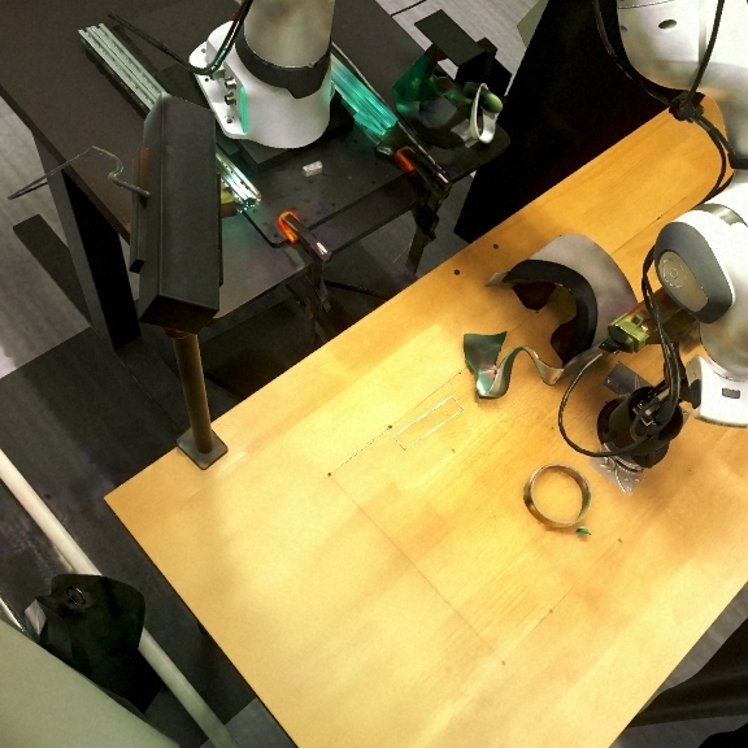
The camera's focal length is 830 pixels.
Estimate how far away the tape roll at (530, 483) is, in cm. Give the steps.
Real size: about 8.7 cm
Edges: (523, 495), (590, 495)
Size in pixels = 590 - 523 = 67 px
Depth = focal length * real size / size in pixels = 830 * 8.7 / 67 = 107.8 cm
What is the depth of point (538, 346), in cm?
117.5
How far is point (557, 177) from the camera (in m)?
1.924
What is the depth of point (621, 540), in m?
1.071
